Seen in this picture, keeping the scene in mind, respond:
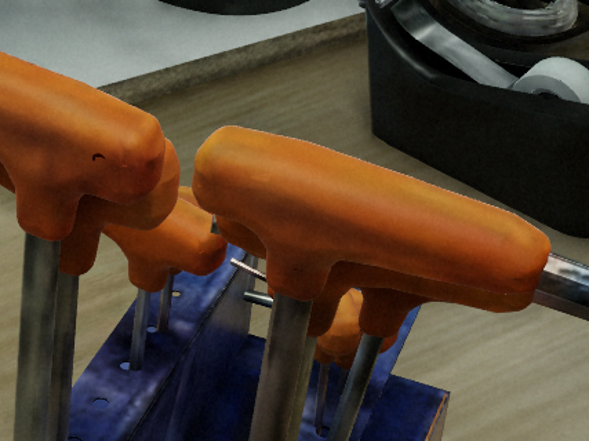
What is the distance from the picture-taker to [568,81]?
0.856 m

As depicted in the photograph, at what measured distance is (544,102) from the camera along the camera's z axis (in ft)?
2.804

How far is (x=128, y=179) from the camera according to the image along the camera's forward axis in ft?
1.577

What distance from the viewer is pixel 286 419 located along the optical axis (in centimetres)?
51.6

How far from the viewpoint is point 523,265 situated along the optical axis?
0.457 metres

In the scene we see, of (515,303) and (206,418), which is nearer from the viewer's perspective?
(515,303)

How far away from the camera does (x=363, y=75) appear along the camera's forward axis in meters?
0.968

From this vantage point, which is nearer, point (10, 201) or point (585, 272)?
point (585, 272)

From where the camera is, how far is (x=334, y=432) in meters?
0.577

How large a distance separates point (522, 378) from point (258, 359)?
0.122m

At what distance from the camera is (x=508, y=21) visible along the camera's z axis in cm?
100.2

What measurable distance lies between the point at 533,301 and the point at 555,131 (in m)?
0.356

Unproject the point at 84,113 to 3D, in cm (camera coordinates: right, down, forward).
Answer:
(-5.2, -2.7, 47.9)

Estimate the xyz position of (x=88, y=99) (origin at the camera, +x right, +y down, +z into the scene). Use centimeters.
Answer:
(-5.2, -3.0, 48.3)

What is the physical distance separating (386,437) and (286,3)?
0.336m

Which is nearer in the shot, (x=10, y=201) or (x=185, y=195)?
(x=185, y=195)

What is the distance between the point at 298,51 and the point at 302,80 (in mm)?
22

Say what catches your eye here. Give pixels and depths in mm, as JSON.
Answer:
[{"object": "small tape roll", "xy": [559, 84], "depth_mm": 856}]
